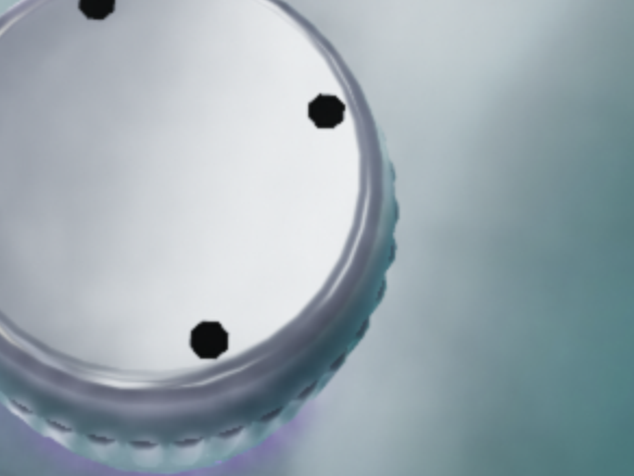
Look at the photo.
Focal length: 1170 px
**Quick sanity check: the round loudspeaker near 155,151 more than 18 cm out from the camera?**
no

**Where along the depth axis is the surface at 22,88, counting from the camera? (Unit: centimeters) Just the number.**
12.7

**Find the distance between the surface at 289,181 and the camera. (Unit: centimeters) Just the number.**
12.8

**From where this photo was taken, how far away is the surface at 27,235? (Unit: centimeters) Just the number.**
12.3

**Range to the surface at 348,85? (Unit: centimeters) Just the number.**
13.2

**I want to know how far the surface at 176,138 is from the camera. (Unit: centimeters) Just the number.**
12.8

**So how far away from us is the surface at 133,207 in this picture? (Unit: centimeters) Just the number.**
12.5

